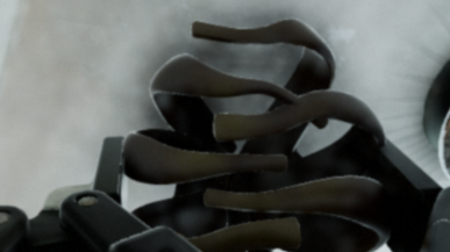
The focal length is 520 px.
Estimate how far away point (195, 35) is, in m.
0.143
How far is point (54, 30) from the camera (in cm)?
15.2
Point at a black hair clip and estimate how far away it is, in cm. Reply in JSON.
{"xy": [273, 202], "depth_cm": 13.4}
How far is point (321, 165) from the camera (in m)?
0.162
